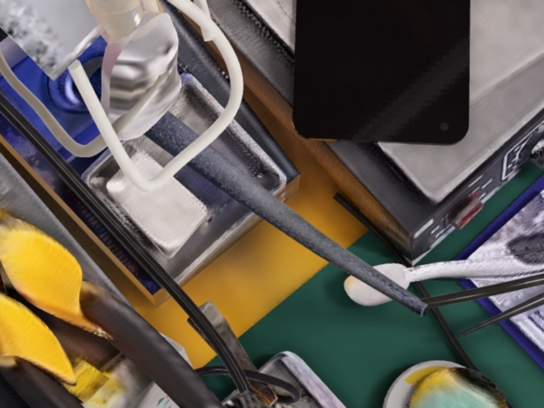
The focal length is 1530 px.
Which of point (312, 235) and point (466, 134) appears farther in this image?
point (466, 134)

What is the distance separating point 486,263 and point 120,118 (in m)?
0.33

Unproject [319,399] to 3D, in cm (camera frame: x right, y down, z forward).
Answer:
(2.1, 8.6, 67.1)

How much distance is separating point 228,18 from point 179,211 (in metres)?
0.10

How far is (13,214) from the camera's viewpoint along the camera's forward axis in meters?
0.55

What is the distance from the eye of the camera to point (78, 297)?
0.54 meters

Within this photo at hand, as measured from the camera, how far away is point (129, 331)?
53.7cm

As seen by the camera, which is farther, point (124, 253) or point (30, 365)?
point (124, 253)

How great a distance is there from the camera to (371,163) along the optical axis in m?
0.66

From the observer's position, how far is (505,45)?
0.66 m

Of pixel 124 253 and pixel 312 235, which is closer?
pixel 312 235

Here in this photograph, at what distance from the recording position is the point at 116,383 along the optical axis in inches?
21.20

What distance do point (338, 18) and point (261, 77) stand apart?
0.143 ft

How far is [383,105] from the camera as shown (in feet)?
2.13

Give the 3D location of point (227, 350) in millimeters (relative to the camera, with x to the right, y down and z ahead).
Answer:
(-18, 59, 609)

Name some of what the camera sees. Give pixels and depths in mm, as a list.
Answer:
- dark grey cable (253,197): 560 mm
- white sponge (178,214): 630 mm

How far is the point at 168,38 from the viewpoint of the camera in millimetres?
344

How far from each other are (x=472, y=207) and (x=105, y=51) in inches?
13.47
